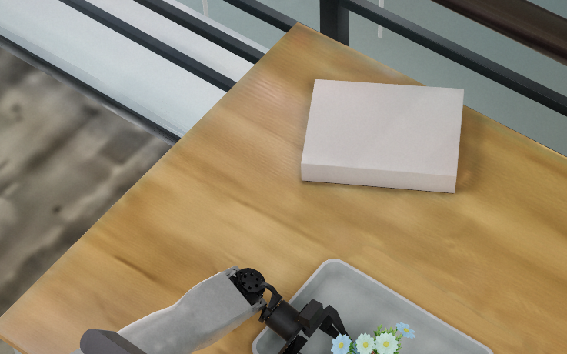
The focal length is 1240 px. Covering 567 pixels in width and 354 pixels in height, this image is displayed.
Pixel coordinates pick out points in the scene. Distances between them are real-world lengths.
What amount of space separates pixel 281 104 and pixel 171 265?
482mm

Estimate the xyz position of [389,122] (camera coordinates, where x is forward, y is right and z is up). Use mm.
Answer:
(2607, 223, 114)

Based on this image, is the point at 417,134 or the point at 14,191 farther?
the point at 14,191

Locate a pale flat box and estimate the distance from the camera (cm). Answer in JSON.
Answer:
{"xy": [395, 125], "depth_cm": 260.1}

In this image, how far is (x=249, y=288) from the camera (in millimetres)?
2245

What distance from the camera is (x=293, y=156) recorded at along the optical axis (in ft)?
8.643

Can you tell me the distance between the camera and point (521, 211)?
2520 mm

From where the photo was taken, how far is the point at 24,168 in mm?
3650

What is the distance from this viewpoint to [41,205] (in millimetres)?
3561

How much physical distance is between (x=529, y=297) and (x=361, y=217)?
1.239 feet

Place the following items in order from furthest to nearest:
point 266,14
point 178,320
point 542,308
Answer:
point 266,14, point 542,308, point 178,320

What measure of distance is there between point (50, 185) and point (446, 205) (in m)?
1.470

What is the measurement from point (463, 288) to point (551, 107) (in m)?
0.538

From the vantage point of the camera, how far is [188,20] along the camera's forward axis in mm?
3417

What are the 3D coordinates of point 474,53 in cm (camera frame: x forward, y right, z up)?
(279.7, 43.0, 27.8)

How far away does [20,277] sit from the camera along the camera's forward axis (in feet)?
11.161

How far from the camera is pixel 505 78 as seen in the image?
2749 mm

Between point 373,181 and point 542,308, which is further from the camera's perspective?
point 373,181
